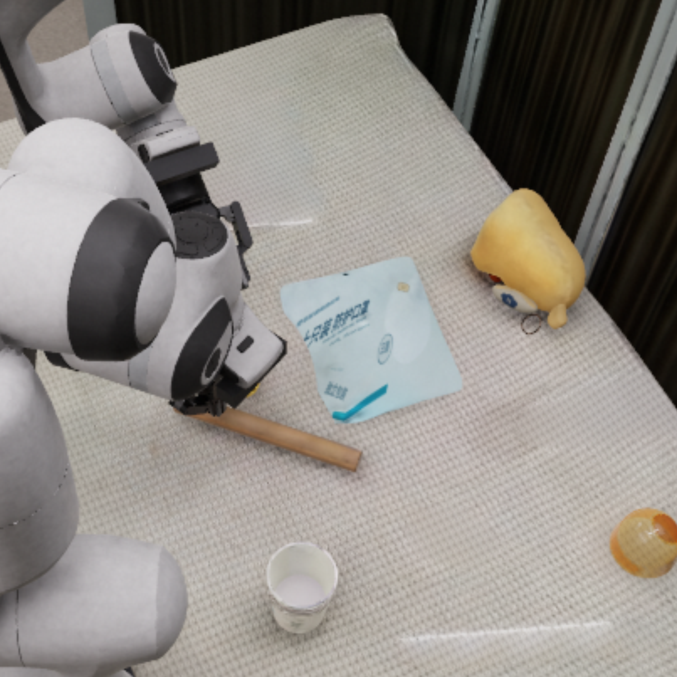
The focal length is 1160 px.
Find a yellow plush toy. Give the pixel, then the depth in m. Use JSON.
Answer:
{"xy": [523, 254], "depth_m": 1.519}

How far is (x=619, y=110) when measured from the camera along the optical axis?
1534 millimetres

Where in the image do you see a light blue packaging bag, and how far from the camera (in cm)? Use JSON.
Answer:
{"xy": [387, 323], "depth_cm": 152.7}

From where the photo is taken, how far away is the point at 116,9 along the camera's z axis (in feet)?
7.94

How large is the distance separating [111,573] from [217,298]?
0.33 m

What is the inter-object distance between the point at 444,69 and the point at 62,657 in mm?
1404

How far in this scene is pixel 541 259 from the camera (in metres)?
1.51

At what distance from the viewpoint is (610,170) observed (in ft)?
5.17

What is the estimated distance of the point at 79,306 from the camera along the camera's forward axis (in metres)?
0.69

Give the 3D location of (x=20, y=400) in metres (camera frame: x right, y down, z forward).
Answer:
(-0.198, 0.039, 0.711)

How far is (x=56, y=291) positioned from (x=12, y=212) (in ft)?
0.18

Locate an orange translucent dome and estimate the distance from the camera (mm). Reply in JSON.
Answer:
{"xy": [659, 541], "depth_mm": 1321}

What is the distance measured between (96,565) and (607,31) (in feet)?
3.31

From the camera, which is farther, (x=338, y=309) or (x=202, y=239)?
(x=338, y=309)

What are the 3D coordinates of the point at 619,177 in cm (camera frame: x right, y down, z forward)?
(36.8, -21.0, 156.8)

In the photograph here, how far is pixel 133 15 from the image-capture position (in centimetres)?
240.5

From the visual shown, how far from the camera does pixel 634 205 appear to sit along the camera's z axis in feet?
5.18

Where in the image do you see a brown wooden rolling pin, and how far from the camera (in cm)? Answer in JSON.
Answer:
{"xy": [291, 439], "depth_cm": 140.3}

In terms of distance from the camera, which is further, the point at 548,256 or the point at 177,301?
the point at 548,256

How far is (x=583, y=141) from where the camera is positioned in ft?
5.42

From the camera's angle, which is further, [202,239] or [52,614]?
[202,239]
